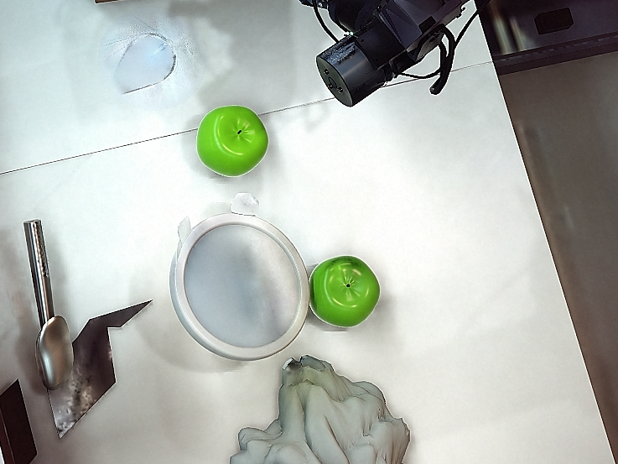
Q1. Depth of the spot at pixel x=199, y=140 from the viewer?
[A] 1.17 m
[B] 2.12 m
A1. [B]

Q2. Now find how far the round food container at x=174, y=278 is from the dark angular plate at x=97, y=374.
[A] 0.74 m
[B] 0.34 m
[C] 0.07 m
[D] 0.16 m
A2. [D]

Q3. How far from the camera would you say the dark angular plate at x=97, y=374 is?
[A] 3.63 m
[B] 2.09 m
A3. [B]

Q4. I'd like to know the distance between the metal utensil at x=49, y=348 and the green apple at x=348, y=297.
[A] 0.33 m
[B] 0.20 m
[C] 0.55 m
[D] 0.90 m
A4. [A]

Q5. What's the camera's distance to the spot at pixel x=248, y=302?
[A] 4.22 m
[B] 2.05 m
[C] 8.69 m
A5. [B]

Q6. How far is the green apple at x=348, y=297 from me, looking through this camera?
[A] 2.10 m
[B] 3.76 m
[C] 1.17 m
[D] 0.65 m
A6. [A]

Q7. How far does the metal utensil at x=49, y=348 lie from the point of view of this shot?
[A] 2.03 m
[B] 1.22 m
[C] 0.73 m
[D] 3.40 m
A7. [A]

Q8. Please verify whether the lens is less than 4.1 m from the round food container at x=174, y=278.
[A] No
[B] Yes
A8. [B]

